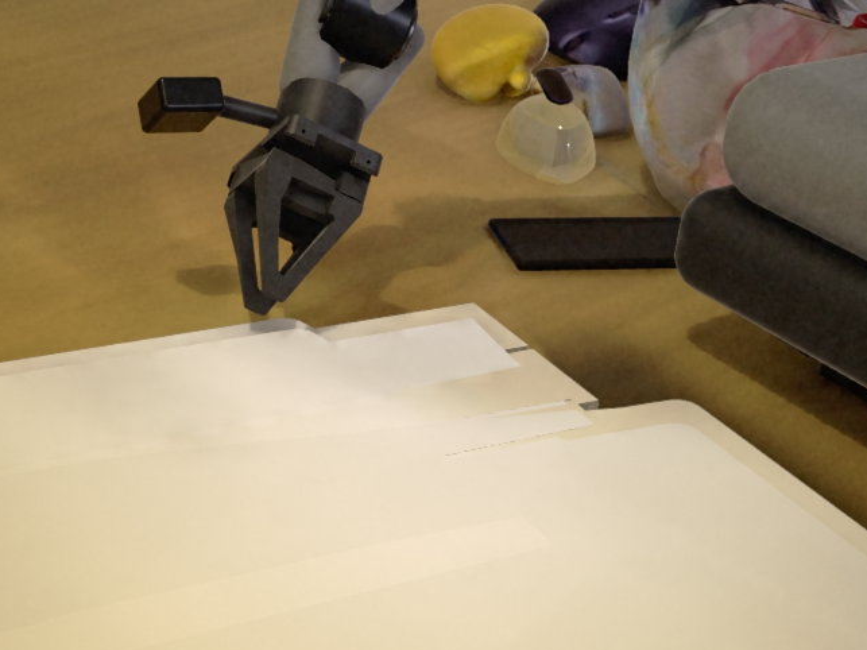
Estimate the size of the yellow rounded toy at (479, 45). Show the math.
Real size: about 8.5 cm
Endpoints: (441, 28), (531, 70)
Size in the image = sqrt((531 - 441)^2 + (70 - 28)^2) = 99 px
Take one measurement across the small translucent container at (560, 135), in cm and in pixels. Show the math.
Real size: about 7.5 cm
Endpoints: (516, 105), (595, 159)
Size in the image = sqrt((595 - 516)^2 + (159 - 105)^2) = 96 px
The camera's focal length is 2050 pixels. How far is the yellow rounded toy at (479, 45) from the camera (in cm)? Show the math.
Distance from the camera = focal length * real size / size in the image = 2050 * 8.5 / 99 = 176.0 cm
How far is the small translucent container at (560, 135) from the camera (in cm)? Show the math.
Distance from the camera = focal length * real size / size in the image = 2050 * 7.5 / 96 = 160.2 cm
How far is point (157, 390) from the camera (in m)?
1.177
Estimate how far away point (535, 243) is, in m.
1.449
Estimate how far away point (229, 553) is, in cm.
104.2
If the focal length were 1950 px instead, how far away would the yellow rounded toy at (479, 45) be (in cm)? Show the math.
Distance from the camera = focal length * real size / size in the image = 1950 * 8.5 / 99 = 167.4 cm
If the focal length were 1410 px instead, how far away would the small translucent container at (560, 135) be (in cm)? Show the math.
Distance from the camera = focal length * real size / size in the image = 1410 * 7.5 / 96 = 110.2 cm
